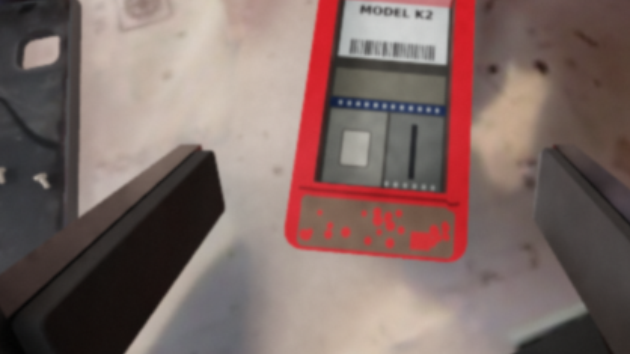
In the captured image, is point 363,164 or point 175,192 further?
point 363,164

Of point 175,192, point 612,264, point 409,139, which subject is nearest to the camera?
point 612,264

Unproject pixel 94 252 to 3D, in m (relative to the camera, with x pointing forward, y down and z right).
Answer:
(0.056, 0.009, -0.026)

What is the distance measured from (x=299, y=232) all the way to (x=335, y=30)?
59mm

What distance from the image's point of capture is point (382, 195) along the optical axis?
0.331ft

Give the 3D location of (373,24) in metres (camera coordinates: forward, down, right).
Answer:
(0.116, -0.048, 0.020)

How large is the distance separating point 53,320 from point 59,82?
4.36 inches

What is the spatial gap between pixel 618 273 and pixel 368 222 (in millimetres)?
61

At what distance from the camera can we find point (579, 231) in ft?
0.18

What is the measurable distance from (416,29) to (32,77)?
12.0cm

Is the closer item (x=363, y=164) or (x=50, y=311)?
(x=50, y=311)

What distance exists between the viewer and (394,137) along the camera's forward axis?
108mm

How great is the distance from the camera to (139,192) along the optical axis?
6.8cm

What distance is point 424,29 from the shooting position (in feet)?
0.37

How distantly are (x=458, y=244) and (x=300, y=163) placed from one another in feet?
0.15

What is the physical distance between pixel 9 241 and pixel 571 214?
143mm

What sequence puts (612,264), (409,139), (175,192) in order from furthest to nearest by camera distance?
(409,139), (175,192), (612,264)

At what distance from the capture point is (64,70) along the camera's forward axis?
0.448 ft

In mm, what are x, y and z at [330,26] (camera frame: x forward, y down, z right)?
(112, -45, 7)

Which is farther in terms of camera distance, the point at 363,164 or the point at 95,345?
the point at 363,164

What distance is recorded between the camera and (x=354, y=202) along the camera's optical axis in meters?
0.10

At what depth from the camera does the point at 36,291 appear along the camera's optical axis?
0.05m

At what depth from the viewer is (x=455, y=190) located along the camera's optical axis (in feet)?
0.32
